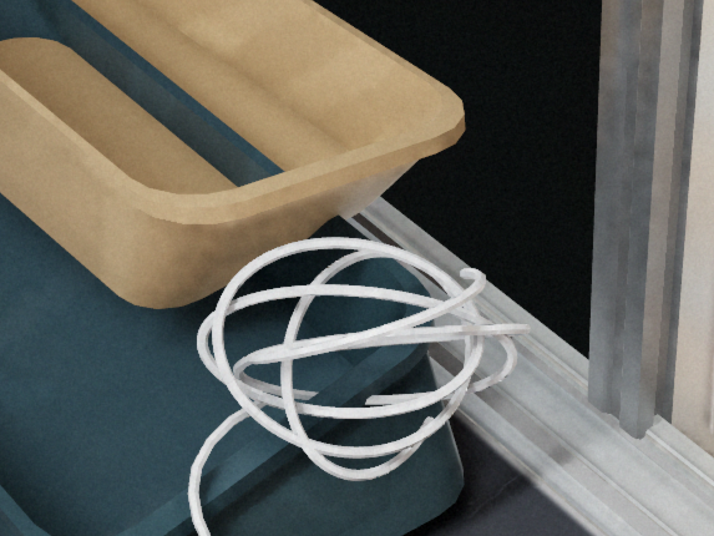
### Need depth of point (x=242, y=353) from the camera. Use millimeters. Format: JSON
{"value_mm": 870}

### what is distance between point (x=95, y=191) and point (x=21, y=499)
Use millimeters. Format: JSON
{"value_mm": 129}

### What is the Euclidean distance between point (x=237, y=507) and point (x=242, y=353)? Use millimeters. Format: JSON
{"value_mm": 130}

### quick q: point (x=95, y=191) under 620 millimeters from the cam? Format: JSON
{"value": false}

